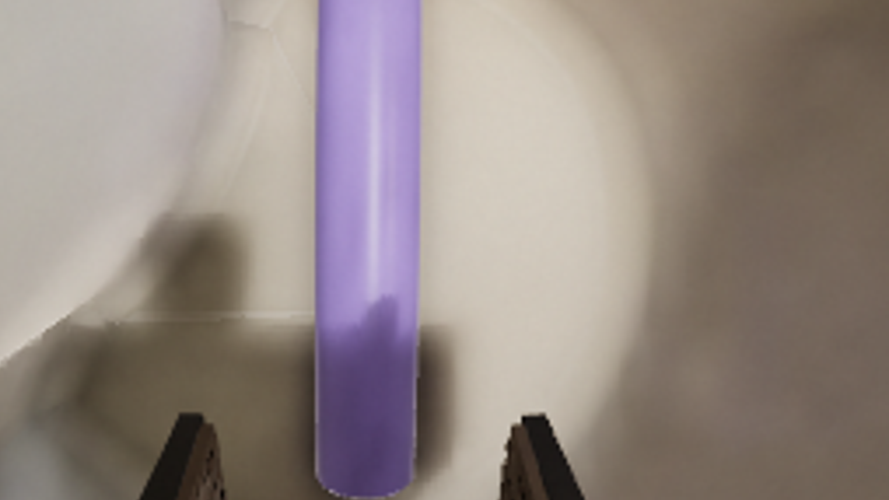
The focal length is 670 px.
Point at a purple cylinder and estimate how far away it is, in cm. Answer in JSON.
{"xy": [365, 197], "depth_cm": 19.2}
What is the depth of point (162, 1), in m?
0.11
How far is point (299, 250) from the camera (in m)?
0.21
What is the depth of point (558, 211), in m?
0.21
